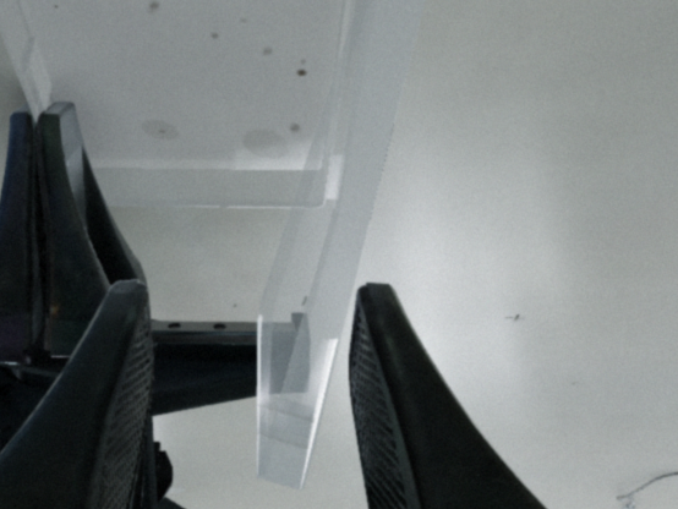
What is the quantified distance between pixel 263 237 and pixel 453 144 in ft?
0.296

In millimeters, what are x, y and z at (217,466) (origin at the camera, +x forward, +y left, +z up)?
(629, 104, -177)

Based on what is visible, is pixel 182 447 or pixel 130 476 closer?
pixel 130 476

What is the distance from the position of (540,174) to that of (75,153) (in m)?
0.161

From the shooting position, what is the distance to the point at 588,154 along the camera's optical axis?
261mm

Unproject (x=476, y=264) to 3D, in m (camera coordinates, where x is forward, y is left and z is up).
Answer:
(0.328, -0.058, -0.004)

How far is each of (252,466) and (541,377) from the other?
28.0cm

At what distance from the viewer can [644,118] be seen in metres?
0.245

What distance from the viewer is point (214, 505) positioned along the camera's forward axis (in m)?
0.768

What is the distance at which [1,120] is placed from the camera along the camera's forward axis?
22.8 cm

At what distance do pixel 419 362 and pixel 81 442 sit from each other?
52 mm

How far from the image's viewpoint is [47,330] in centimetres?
21.1

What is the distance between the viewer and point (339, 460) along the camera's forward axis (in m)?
0.615

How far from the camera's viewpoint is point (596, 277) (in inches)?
13.47

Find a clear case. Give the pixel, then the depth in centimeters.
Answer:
(184,9), 18.9 centimeters

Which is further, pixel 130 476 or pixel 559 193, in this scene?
pixel 559 193

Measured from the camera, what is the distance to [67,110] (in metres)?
0.211
